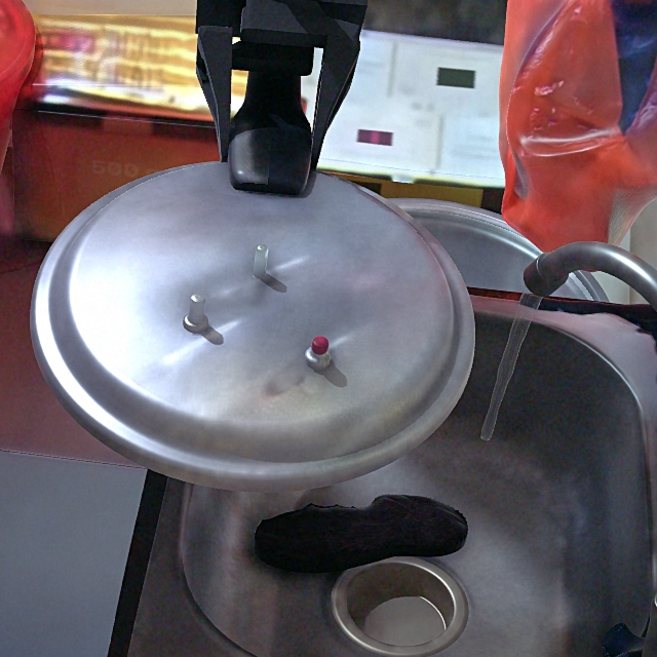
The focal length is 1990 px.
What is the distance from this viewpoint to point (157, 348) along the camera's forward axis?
3.512 ft

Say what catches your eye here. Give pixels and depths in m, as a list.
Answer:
- large steel pot lid (325,344): 1.061 m
- metal tap (625,267): 1.137 m

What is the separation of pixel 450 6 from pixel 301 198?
5.210 feet

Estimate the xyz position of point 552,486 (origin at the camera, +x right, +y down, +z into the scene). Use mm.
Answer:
(179, 125, 1583)

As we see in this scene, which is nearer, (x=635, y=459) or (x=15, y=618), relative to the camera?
(x=635, y=459)

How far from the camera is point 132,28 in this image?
2.62 meters

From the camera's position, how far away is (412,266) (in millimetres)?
1135

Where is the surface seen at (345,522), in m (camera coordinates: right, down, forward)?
(0.013, 0.148, 1.520)

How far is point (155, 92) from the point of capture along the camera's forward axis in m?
2.54

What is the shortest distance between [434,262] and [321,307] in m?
0.08

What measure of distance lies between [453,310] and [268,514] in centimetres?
45.8

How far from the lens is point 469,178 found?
2477mm

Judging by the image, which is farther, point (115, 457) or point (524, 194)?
point (115, 457)

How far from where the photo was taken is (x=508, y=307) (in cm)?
156.0

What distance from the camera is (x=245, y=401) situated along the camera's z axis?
1052mm

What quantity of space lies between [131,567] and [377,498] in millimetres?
288

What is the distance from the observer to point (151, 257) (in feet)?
3.66

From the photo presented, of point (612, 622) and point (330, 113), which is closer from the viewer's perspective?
point (330, 113)
